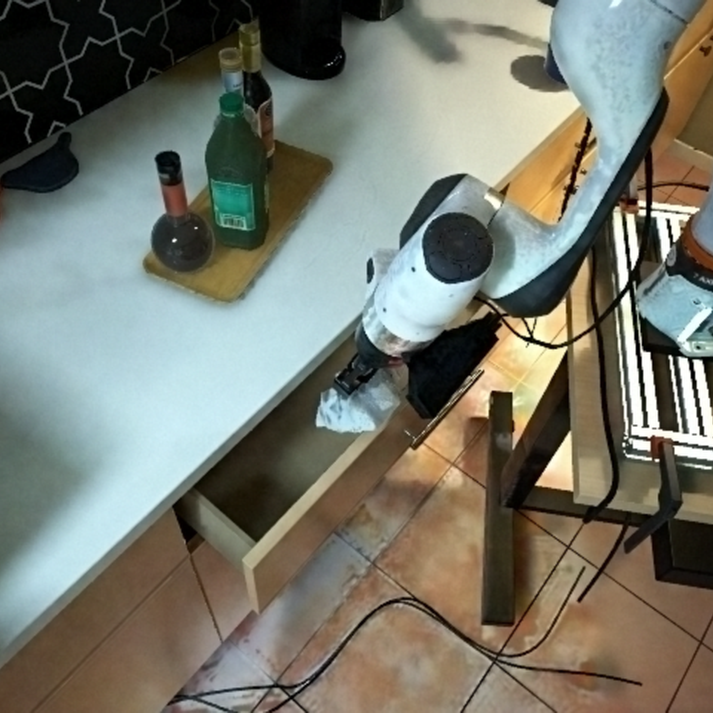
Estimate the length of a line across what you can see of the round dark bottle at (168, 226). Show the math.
Actual span ≈ 7.2 cm
Opposite edges: (151, 235), (197, 212)
Apparent span = √((197 - 151)² + (235 - 212)²) = 51 px
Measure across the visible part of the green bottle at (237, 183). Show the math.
Actual span ≈ 8.2 cm
Opposite edges: (209, 185), (267, 182)
Apparent span = √((267 - 209)² + (185 - 182)²) = 58 px
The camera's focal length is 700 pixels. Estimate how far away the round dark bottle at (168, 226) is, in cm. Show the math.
Depth = focal length · actual span / apparent span = 700 · 7.2 / 51 = 98.8 cm
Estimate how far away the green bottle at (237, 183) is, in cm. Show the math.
Depth = focal length · actual span / apparent span = 700 · 8.2 / 58 = 99.0 cm
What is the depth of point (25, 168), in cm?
115.1
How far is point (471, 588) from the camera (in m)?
1.727
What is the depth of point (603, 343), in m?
1.144
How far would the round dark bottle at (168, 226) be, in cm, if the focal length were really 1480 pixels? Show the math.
Depth = focal length · actual span / apparent span = 1480 · 7.2 / 51 = 208.9 cm
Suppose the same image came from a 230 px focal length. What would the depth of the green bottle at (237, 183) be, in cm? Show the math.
Depth = focal length · actual span / apparent span = 230 · 8.2 / 58 = 32.5 cm
